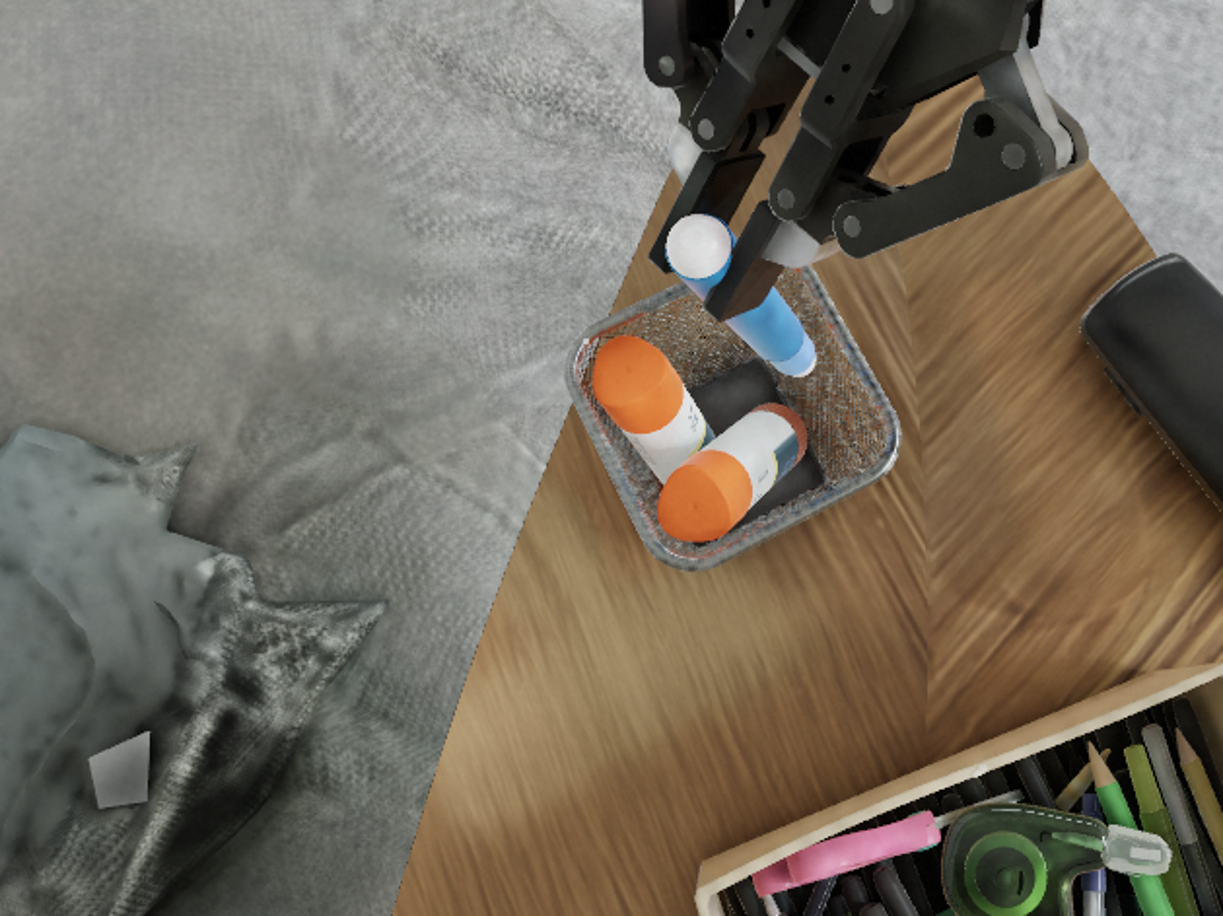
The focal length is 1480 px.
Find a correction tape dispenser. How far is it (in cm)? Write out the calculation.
Location: (1019, 891)
Edge pixels: (943, 857), (1071, 883)
Size in pixels = sqrt((1071 - 943)**2 + (883 - 857)**2) = 131 px
Actual size ~ 4.6 cm
Depth = focal length * actual size / size in pixels = 1480 * 4.6 / 131 = 52.0 cm
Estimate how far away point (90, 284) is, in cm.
108.1
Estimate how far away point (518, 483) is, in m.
1.09
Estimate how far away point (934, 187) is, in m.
0.34
